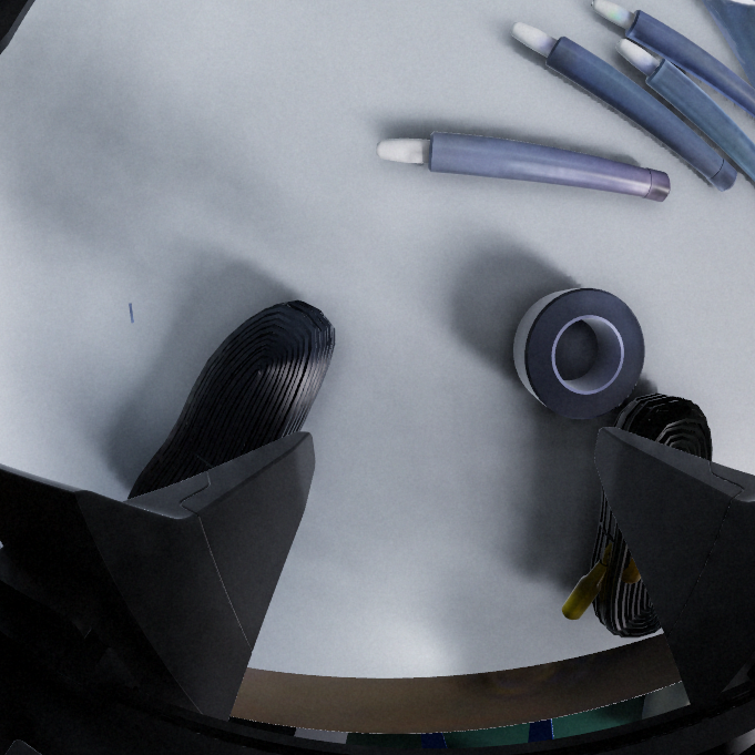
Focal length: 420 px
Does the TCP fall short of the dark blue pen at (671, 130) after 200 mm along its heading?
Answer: no
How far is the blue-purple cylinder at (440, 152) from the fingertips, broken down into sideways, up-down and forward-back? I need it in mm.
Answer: Relative to the gripper's fingertips, the blue-purple cylinder is positioned 4 mm to the left, 86 mm up and 65 mm forward.
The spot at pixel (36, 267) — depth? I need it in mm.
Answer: The distance between the lens and the spot at pixel (36, 267) is 178 mm.
